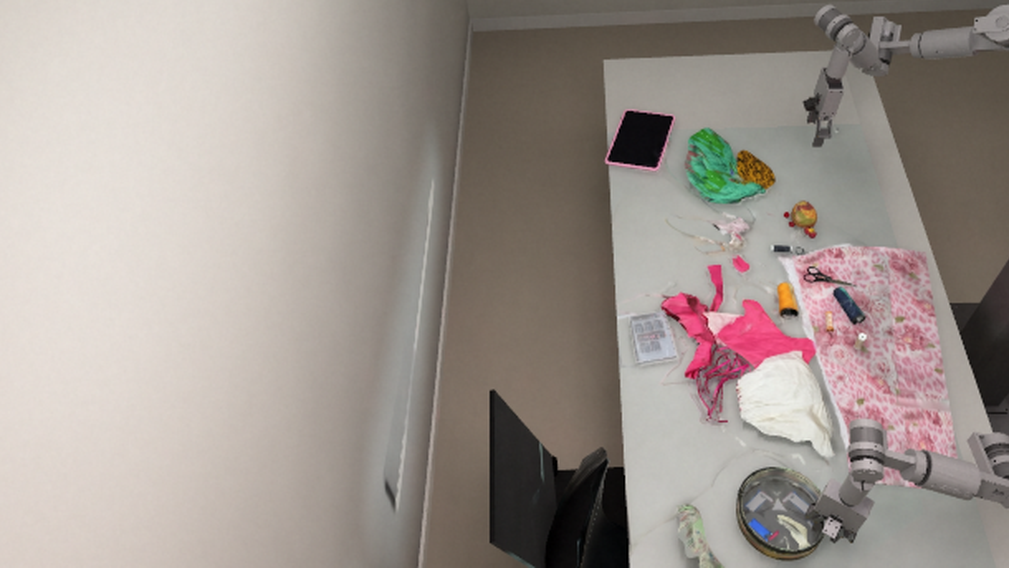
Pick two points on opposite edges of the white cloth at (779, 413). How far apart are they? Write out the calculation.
Physical span ≈ 19.8 cm
Edge pixels: (752, 423), (823, 398)
Span in pixels = √((823 − 752)² + (423 − 398)²) = 75 px
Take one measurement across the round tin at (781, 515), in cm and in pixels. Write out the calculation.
Physical span ≈ 20.6 cm
Edge pixels: (781, 467), (781, 560)
Span in pixels = 560 − 467 = 93 px
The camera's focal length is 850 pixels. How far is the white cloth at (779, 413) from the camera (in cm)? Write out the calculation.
Depth = focal length × physical span / span in pixels = 850 × 19.8 / 75 = 224.4 cm
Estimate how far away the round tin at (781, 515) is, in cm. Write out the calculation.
Depth = focal length × physical span / span in pixels = 850 × 20.6 / 93 = 188.3 cm
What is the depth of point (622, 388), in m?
2.230
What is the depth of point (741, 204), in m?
2.565
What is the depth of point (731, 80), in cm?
289.3
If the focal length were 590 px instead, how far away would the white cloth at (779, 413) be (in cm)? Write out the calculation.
Depth = focal length × physical span / span in pixels = 590 × 19.8 / 75 = 155.8 cm
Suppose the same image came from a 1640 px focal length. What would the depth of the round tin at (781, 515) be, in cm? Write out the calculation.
Depth = focal length × physical span / span in pixels = 1640 × 20.6 / 93 = 363.3 cm
